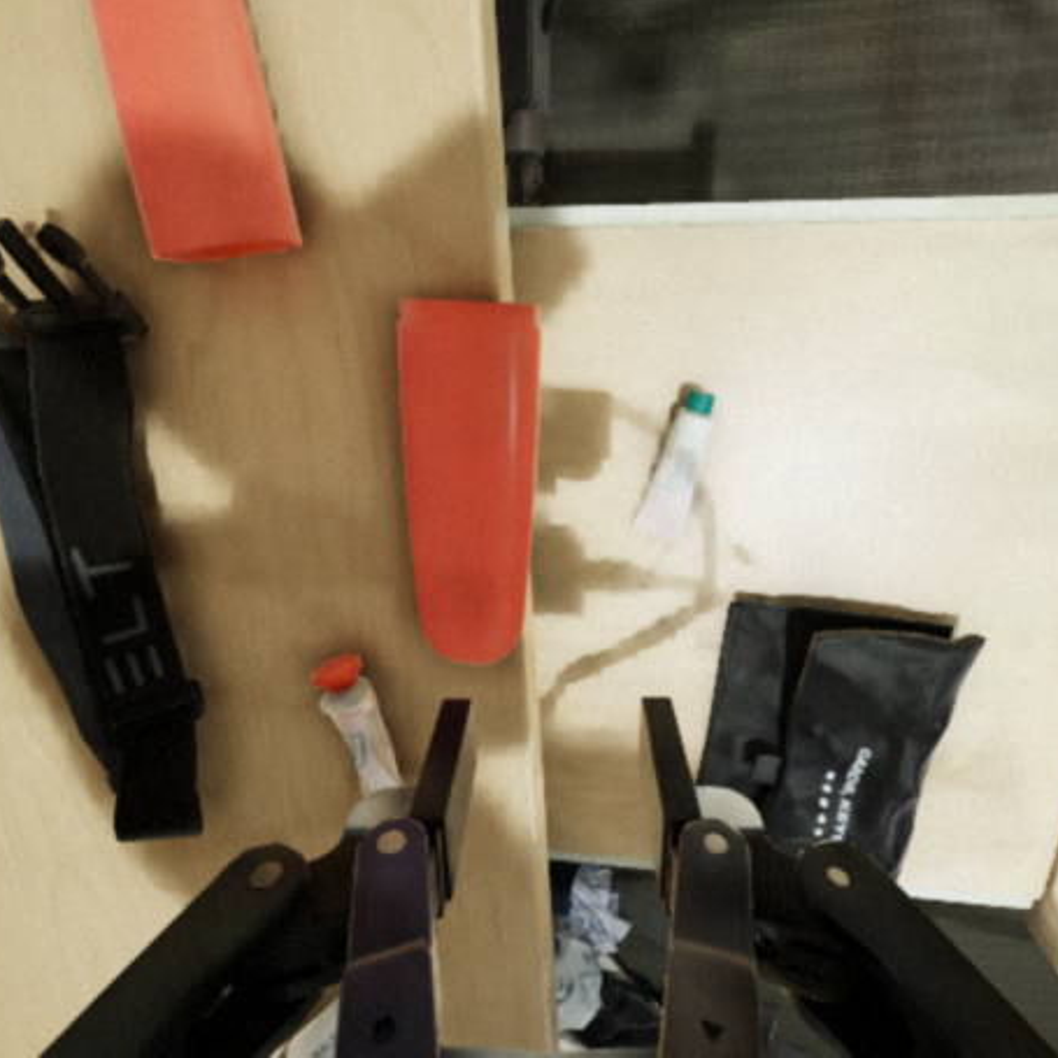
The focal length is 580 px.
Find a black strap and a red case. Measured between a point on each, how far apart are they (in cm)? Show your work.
Black strap: at (87, 484), depth ≈ 18.8 cm
Red case: at (470, 449), depth ≈ 17.4 cm
Difference across the image ≈ 12.8 cm
Depth difference = 18.8 - 17.4 = 1.4 cm
Total distance = √(difference across the image² + depth difference²) = √(12.8² + 1.4²) = 12.9 cm
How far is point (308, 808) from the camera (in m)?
0.246
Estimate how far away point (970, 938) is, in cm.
117.6
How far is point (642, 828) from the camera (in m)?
0.322
